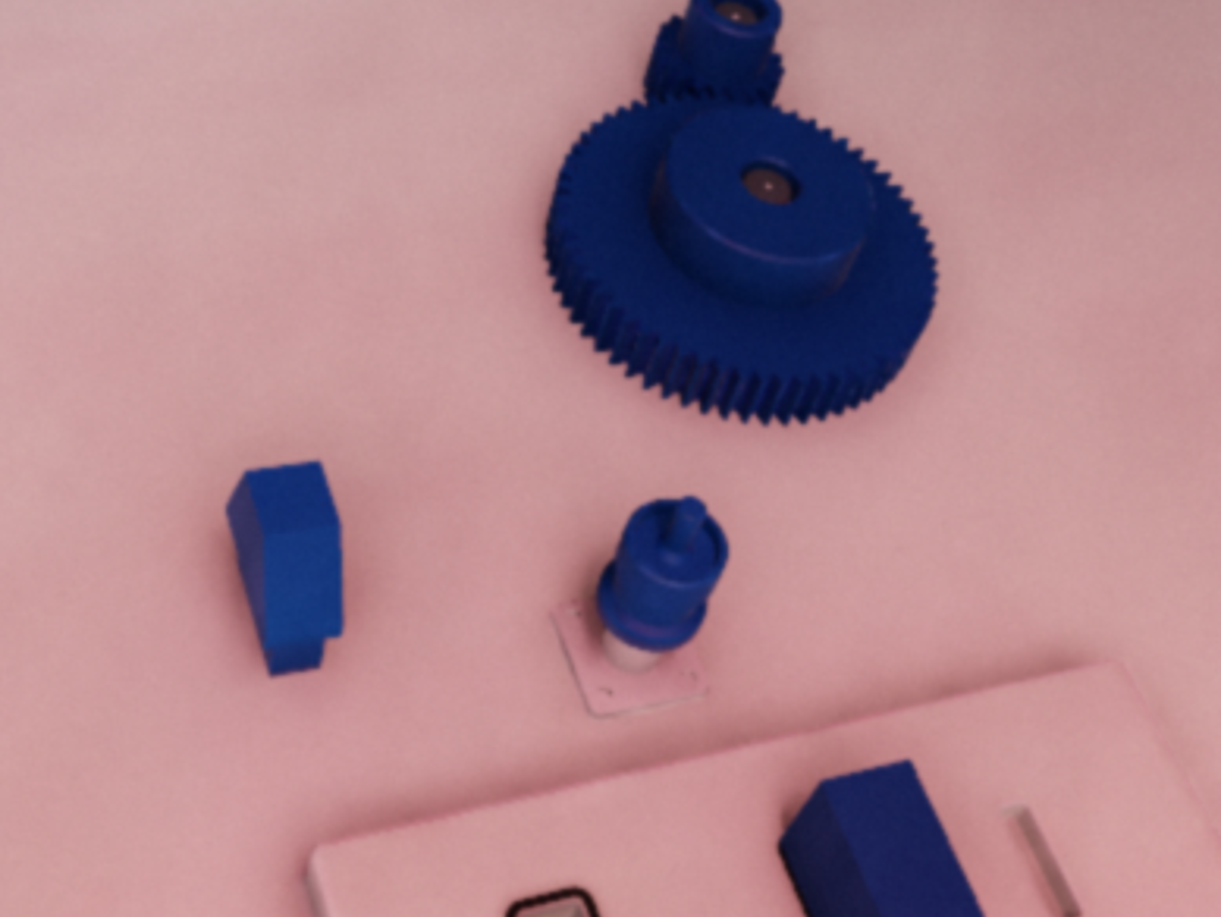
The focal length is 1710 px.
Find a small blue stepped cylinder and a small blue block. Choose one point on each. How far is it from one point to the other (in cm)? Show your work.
Small blue stepped cylinder: pixel (663, 598), depth ≈ 20.9 cm
Small blue block: pixel (299, 610), depth ≈ 20.6 cm
Gap in the image plane ≈ 4.4 cm
Depth gap = 20.9 - 20.6 = 0.3 cm
Total distance = √(gap in the image plane² + depth gap²) = √(4.4² + 0.3²) = 4.4 cm
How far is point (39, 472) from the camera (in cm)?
22.5
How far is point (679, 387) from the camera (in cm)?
25.8
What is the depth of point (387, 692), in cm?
22.0
